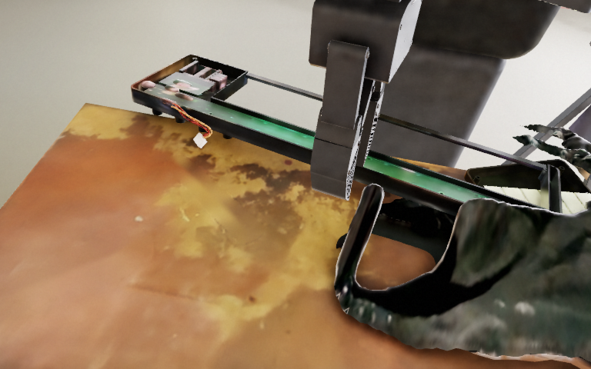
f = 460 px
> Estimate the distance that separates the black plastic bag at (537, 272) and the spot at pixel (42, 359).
0.39 m
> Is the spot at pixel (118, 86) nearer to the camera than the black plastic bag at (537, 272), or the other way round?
the black plastic bag at (537, 272)
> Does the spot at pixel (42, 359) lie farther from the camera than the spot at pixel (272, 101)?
nope
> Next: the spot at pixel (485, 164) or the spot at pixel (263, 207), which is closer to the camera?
the spot at pixel (263, 207)
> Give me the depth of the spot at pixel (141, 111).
1.70 m
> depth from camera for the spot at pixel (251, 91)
1.85 m
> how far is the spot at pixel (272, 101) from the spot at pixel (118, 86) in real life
0.60 m
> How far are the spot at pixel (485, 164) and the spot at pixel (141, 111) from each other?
1.28 m
